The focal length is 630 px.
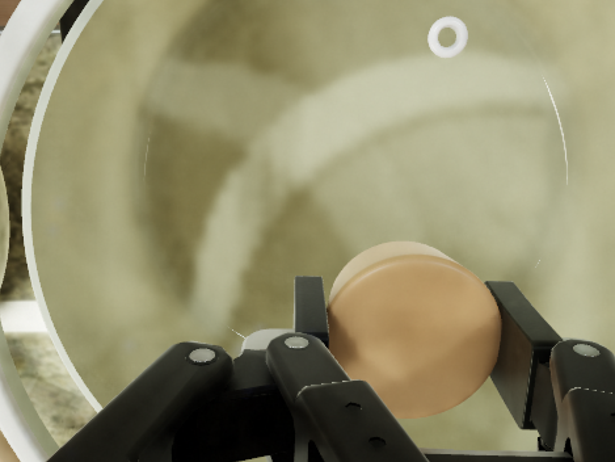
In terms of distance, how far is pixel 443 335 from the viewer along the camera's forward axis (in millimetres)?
154

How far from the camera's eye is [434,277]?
14.9 centimetres

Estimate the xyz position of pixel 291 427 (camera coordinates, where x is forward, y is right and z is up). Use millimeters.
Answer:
(123, -3, -38)

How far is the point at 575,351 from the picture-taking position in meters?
0.13

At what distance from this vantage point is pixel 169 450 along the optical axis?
0.334 feet

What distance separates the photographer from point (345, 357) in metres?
0.15

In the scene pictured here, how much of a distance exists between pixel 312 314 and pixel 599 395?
0.202ft

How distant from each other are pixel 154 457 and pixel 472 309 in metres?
0.09

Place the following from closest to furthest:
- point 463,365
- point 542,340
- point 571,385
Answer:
point 571,385
point 542,340
point 463,365

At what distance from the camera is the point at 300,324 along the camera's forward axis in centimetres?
13.8

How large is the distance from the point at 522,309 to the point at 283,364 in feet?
0.21

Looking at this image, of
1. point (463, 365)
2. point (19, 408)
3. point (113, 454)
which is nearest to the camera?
point (113, 454)

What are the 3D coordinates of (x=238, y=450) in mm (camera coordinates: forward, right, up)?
(120, -13, -42)

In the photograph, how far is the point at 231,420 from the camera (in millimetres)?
118

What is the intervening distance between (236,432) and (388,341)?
0.162ft

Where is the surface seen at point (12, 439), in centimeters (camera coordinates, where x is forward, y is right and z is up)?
(18.2, -8.7, -6.1)

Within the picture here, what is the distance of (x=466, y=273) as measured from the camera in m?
0.15

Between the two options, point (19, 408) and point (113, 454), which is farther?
point (19, 408)

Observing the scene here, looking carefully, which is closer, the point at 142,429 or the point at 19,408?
the point at 142,429

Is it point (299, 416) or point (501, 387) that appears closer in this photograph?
point (299, 416)

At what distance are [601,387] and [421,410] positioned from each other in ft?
0.18

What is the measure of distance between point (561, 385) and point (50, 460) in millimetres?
87

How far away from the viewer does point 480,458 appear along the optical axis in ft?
0.33
